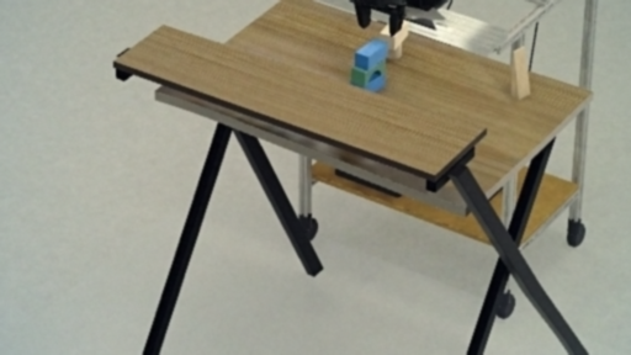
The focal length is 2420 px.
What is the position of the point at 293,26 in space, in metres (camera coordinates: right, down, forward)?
(-0.040, -0.278, 4.471)

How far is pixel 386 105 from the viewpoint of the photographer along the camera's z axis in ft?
13.124

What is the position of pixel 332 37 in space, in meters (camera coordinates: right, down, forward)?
(0.030, -0.256, 4.438)

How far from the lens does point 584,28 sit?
4.822 metres

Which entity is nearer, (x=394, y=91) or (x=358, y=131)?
(x=358, y=131)

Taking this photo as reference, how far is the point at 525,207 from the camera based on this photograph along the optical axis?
4.199m

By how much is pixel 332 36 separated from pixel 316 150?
393 mm

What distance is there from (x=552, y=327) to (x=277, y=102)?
0.783m

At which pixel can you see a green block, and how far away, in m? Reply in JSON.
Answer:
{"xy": [362, 74], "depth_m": 4.228}

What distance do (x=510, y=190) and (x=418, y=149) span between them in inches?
34.15

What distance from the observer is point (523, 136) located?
416.7 cm

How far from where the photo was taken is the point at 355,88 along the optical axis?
4044 mm

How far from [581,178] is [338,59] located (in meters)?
0.847

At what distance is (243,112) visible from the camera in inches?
157.45

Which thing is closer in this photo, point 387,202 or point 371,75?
point 371,75

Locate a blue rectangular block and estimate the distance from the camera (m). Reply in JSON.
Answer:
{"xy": [364, 54], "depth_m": 4.216}

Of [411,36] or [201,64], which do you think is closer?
[201,64]

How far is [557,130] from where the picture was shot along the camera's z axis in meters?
4.197

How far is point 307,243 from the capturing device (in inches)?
195.24
